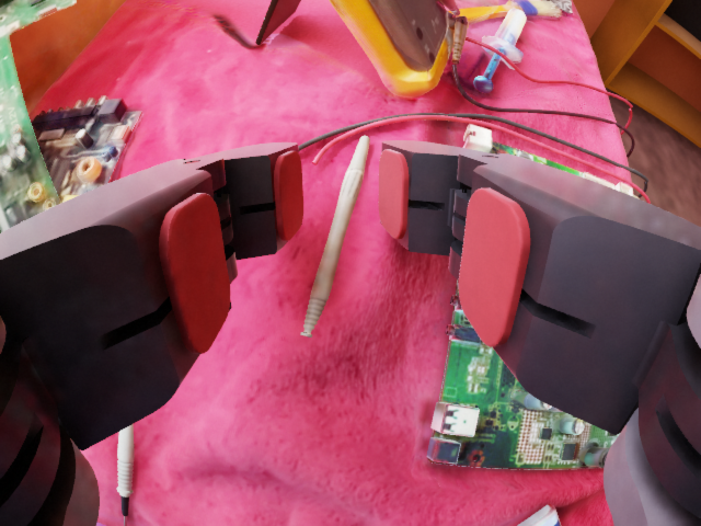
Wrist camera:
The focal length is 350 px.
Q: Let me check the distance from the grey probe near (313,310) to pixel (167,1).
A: 36.3 cm
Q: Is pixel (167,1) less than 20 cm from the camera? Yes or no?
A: no
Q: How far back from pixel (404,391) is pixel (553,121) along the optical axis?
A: 6.7 cm
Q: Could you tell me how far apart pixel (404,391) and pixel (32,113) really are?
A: 39.7 cm
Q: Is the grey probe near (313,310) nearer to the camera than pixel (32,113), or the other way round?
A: the grey probe near (313,310)
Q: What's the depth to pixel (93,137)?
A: 20.4 cm
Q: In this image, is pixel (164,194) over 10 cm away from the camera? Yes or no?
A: no
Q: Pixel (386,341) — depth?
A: 16.5 cm
